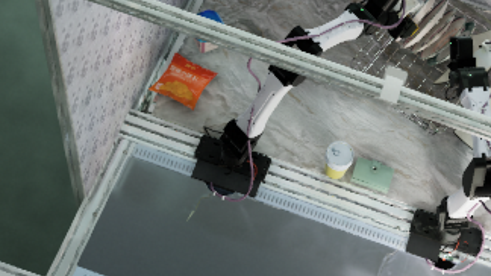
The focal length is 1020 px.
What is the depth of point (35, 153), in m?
3.48
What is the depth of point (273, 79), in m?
2.53
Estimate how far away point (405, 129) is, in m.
2.89
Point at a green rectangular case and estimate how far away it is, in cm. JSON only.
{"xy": [370, 176], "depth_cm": 277.6}
